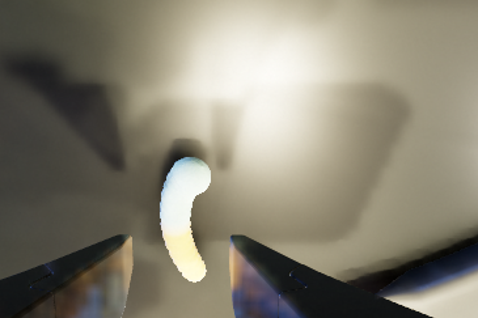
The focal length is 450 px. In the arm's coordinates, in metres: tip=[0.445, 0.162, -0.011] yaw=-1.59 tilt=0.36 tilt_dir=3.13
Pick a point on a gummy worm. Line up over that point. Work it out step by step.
Gummy worm: at (177, 232)
Where the gripper would land: (182, 214)
Offset right in the image ≈ -0.002 m
Offset up in the image ≈ -0.007 m
Image right, in the arm's axes = (cos(yaw), sin(yaw)) = (cos(-1.59), sin(-1.59)) = (-0.019, -1.000)
Image up, in the arm's axes = (-sin(yaw), cos(yaw)) = (1.000, -0.019)
Move = offset right · image right + offset up · image up = -0.002 · (-0.019, -1.000) + (-0.007) · (1.000, -0.019) = (-0.007, 0.002) m
New position = tip + move = (0.445, 0.162) + (-0.007, 0.002) = (0.438, 0.164) m
Length of the move = √((-0.007)² + 0.002²) = 0.007 m
Lined up before moving (within 0.02 m)? 0.007 < 0.02, so yes
